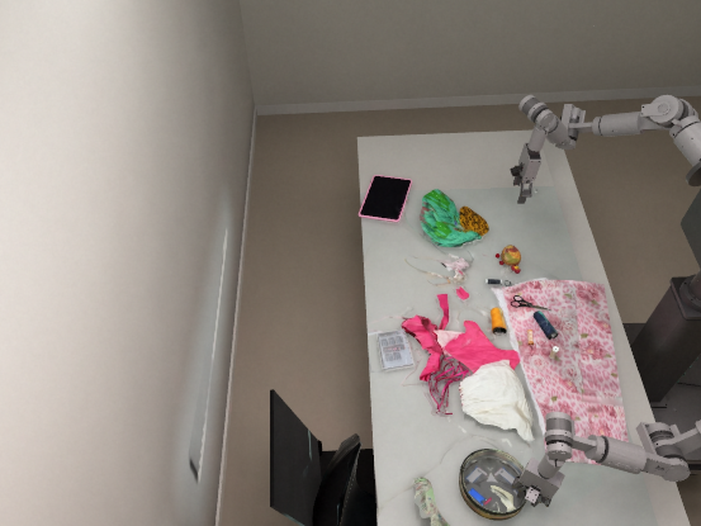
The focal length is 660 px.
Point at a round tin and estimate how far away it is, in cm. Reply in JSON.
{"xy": [503, 469], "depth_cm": 200.3}
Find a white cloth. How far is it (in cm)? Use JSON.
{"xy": [486, 392], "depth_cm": 213.7}
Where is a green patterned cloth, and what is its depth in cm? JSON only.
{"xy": [439, 228], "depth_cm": 257.8}
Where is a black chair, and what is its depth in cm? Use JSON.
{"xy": [308, 463], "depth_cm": 215.6}
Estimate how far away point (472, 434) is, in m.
2.100
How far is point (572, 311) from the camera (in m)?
2.342
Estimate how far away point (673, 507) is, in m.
1.911
